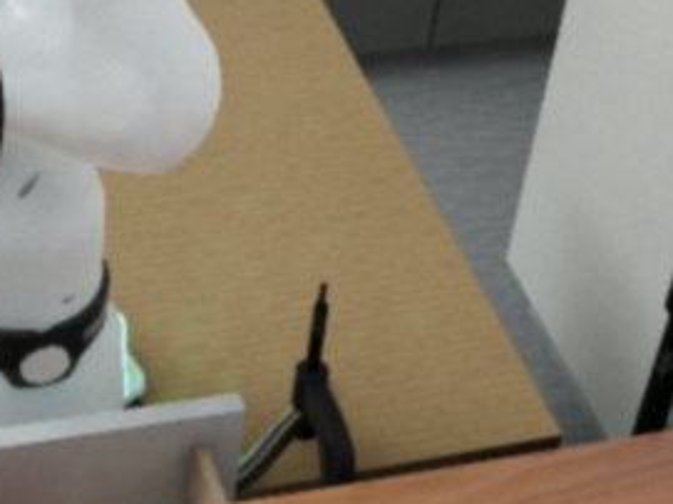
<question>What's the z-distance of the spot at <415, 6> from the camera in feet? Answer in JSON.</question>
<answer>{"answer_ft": 9.1}</answer>
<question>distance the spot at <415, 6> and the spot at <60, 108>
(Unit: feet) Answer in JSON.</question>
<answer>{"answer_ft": 5.4}</answer>
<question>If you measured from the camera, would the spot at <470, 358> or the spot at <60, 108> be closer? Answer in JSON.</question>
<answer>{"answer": "spot at <60, 108>"}</answer>
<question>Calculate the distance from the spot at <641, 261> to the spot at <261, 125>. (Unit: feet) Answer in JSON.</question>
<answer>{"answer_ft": 1.7}</answer>
